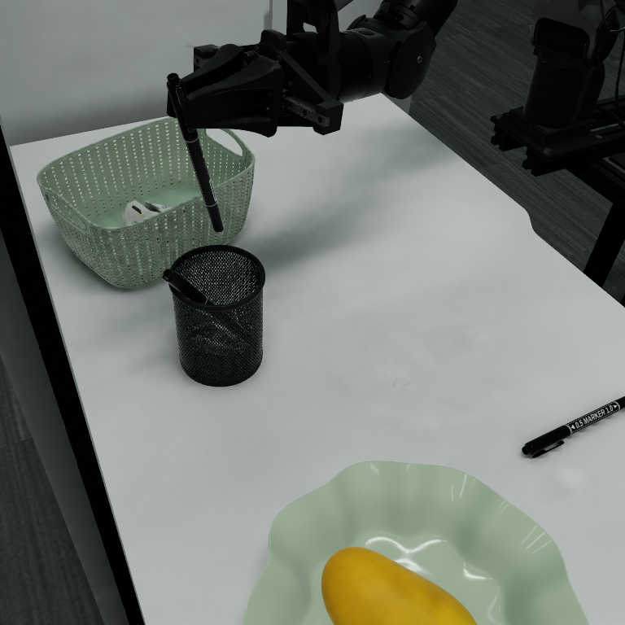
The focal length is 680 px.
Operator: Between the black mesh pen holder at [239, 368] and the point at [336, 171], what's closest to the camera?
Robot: the black mesh pen holder at [239, 368]
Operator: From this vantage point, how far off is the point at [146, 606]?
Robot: approx. 48.0cm
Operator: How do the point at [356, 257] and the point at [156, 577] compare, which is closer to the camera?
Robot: the point at [156, 577]
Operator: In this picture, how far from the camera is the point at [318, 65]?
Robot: approx. 51.7cm
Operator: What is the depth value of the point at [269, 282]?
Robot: approx. 73.6cm
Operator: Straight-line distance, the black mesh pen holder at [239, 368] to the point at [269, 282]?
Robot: approx. 14.7cm
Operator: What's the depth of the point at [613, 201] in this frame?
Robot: approx. 96.3cm
